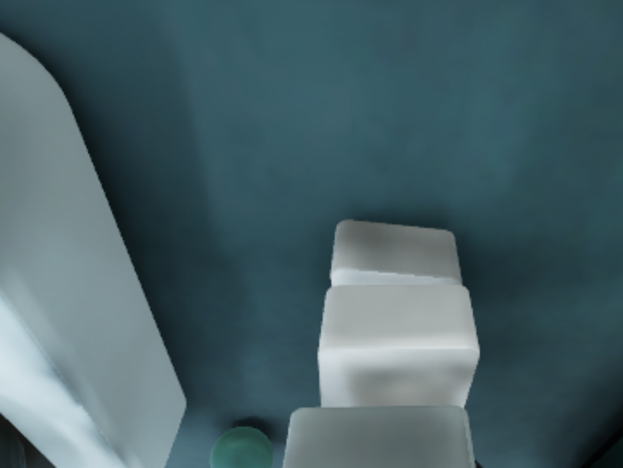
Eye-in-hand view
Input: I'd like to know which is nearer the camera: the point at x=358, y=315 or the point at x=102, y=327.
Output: point at x=358, y=315
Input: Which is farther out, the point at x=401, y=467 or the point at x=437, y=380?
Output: point at x=437, y=380
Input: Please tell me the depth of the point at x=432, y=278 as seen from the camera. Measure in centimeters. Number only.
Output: 11.8
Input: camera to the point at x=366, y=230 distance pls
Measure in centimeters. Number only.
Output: 13.2
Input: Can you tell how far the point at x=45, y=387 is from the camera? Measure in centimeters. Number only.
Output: 12.9
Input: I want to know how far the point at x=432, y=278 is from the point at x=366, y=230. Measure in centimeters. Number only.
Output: 2.5
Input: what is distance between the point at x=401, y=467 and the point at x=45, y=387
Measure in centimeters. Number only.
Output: 9.6
